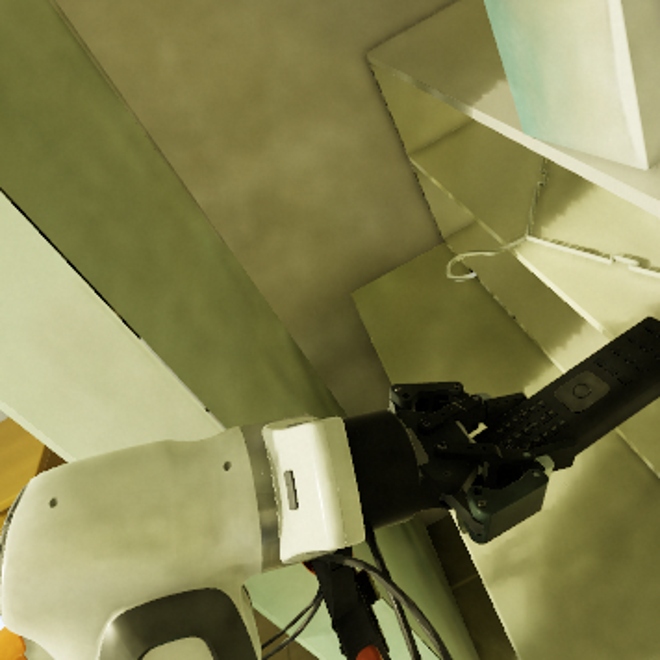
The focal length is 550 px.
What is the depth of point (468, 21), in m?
0.763
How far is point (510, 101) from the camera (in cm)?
51.1
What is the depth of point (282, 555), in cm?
30.7
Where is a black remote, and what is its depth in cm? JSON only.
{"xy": [564, 403], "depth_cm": 41.6}
